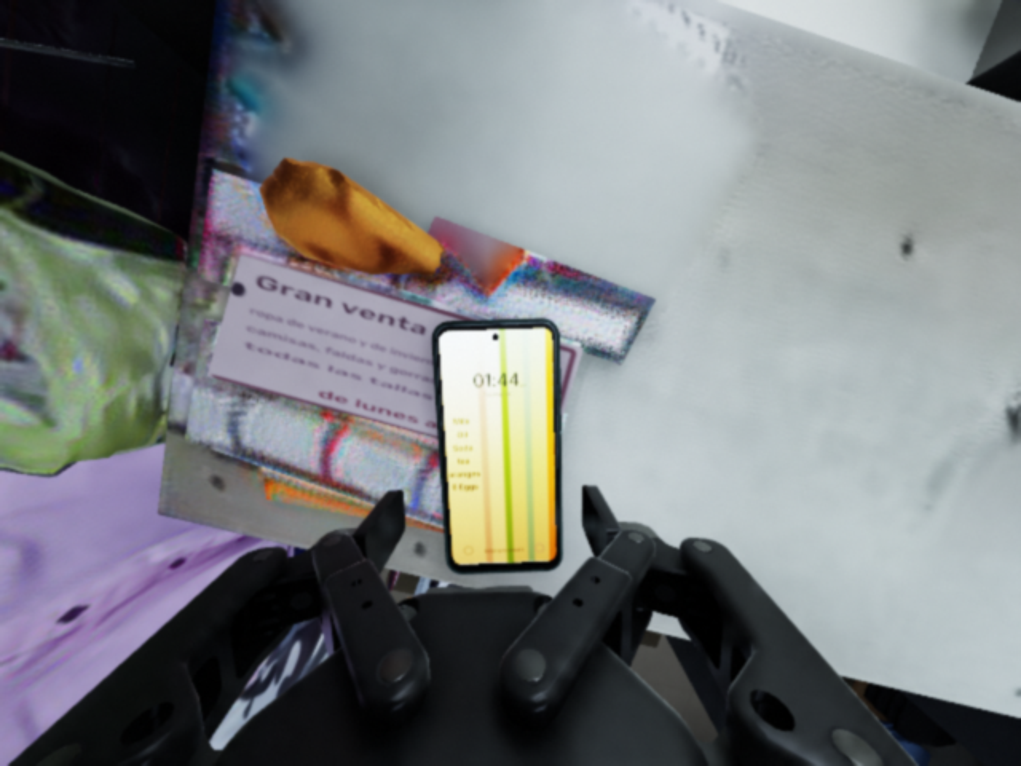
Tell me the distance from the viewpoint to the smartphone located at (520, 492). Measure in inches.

I'd estimate 7.7 in.

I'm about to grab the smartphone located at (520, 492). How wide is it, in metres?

0.079 m wide.

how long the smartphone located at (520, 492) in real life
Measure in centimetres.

It measures roughly 17.0 cm.

